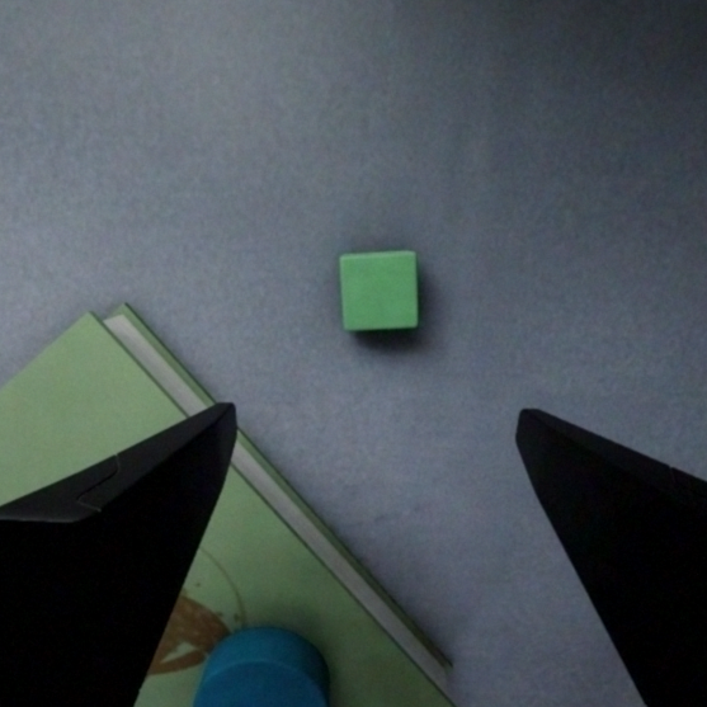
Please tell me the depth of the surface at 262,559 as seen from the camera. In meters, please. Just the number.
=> 0.164
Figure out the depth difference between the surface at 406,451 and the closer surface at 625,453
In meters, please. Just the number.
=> 0.100
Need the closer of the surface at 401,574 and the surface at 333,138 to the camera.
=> surface at 333,138
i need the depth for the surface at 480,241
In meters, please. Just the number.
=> 0.157
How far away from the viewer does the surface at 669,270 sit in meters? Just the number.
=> 0.160
